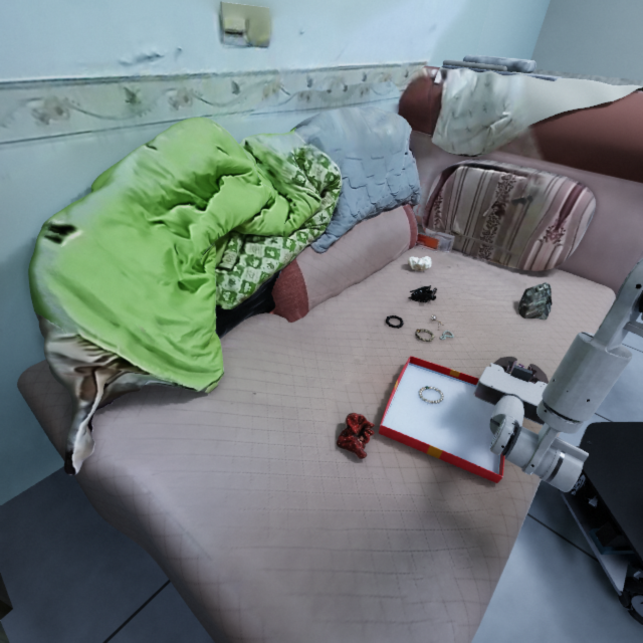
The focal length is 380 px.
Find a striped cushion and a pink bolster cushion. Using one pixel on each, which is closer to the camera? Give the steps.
Striped cushion: pixel (498, 219), depth ≈ 149.6 cm
Pink bolster cushion: pixel (310, 281), depth ≈ 120.4 cm
Depths: 120.4 < 149.6
Closer to the camera: pink bolster cushion
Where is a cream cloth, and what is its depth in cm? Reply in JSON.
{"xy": [482, 99], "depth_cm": 150.1}
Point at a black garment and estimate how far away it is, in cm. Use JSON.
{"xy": [256, 305], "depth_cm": 113.2}
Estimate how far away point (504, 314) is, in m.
1.294
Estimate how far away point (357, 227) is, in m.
1.377
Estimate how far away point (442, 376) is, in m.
1.030
